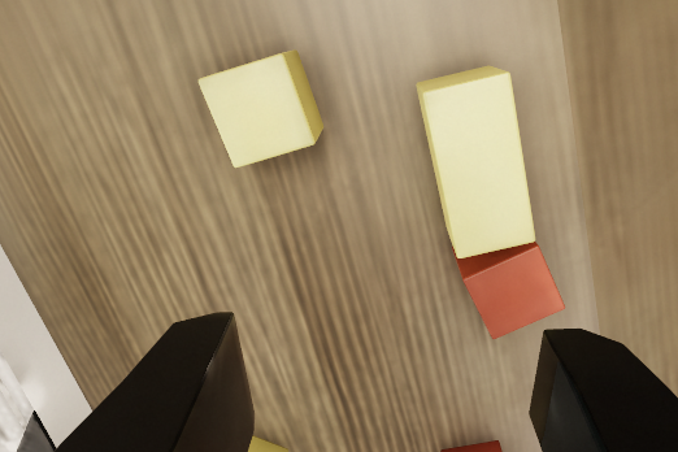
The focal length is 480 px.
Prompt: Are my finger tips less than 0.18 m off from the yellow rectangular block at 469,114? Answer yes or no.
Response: yes

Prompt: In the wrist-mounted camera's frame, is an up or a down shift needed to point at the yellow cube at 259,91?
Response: up

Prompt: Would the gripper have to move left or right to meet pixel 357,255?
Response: left

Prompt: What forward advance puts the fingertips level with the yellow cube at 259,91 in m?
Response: 0.078

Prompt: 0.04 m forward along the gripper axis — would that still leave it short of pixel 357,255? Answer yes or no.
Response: yes

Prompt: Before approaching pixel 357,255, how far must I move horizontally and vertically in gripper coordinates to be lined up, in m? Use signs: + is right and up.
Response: (-0.016, -0.041)

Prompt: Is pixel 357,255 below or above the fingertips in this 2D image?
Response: above

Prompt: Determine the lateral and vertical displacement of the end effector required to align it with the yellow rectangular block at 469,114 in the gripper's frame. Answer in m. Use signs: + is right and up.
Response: (0.023, 0.024)

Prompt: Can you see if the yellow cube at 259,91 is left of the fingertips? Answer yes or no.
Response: yes

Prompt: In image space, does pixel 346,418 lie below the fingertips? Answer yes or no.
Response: yes

